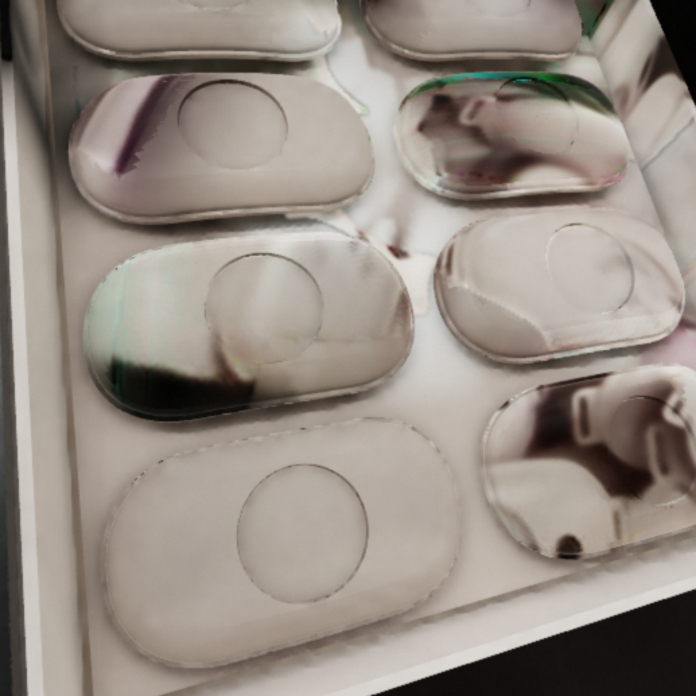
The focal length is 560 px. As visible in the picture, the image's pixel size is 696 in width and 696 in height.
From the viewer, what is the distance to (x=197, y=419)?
280 millimetres

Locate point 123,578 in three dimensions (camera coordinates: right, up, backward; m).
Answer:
(-0.098, -0.100, -0.250)

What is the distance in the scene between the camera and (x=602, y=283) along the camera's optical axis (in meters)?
0.331

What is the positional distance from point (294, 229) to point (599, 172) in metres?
0.210

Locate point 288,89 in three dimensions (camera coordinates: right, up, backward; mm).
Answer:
(-35, 153, -324)

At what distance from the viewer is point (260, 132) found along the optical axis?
1.024ft

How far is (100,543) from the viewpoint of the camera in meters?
0.267

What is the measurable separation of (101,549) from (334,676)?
0.119 meters

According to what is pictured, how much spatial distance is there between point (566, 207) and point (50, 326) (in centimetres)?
32.5

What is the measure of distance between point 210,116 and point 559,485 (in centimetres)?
27.6

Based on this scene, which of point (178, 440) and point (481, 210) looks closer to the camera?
point (178, 440)

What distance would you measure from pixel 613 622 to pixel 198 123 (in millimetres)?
764

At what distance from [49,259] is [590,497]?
30.8cm

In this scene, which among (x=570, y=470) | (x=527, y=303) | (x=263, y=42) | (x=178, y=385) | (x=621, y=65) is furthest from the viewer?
(x=621, y=65)

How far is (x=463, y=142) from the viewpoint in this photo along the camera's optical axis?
0.344 meters

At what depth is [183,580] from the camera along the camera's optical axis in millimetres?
245

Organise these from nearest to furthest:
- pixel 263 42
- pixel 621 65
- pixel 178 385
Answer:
pixel 178 385 < pixel 263 42 < pixel 621 65

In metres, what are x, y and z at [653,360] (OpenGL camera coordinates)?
(0.199, -0.008, -0.358)

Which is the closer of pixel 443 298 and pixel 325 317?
pixel 325 317

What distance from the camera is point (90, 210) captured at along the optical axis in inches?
12.21

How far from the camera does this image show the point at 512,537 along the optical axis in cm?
30.7

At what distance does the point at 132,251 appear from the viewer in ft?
1.013

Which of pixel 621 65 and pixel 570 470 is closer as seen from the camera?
pixel 570 470
